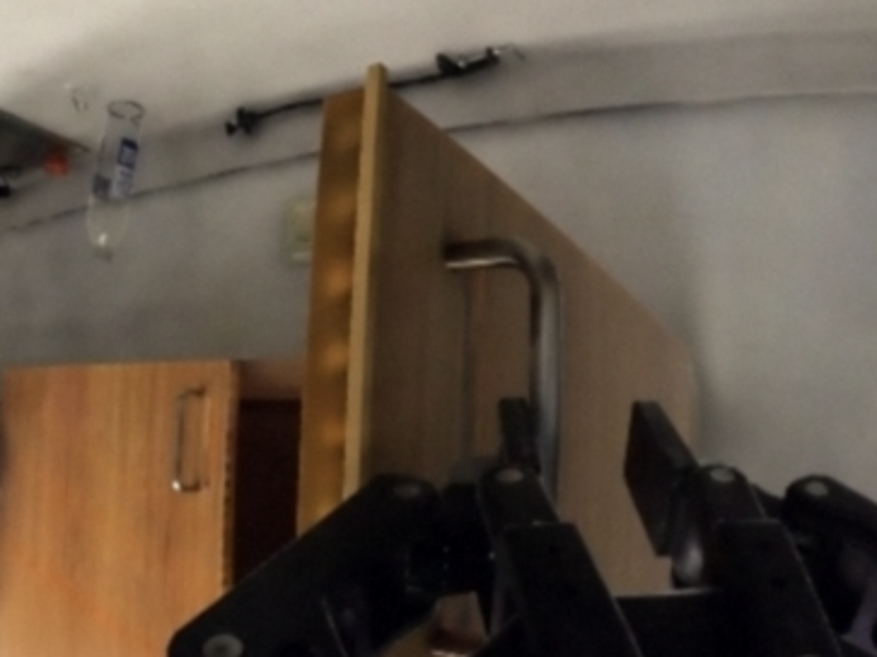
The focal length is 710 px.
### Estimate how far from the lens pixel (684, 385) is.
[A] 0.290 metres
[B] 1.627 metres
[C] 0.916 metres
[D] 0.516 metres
D

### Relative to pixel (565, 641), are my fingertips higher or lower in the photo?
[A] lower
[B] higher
B

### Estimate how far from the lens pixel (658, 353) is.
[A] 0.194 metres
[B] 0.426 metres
B

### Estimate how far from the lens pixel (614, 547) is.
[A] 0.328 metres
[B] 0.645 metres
A

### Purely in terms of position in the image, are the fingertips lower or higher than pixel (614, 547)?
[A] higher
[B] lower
A

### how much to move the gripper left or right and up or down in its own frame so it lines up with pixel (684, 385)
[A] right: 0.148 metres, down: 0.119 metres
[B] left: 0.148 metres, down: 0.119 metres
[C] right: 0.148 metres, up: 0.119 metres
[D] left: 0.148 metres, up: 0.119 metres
A

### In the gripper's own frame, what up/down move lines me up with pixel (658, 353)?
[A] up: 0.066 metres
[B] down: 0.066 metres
B

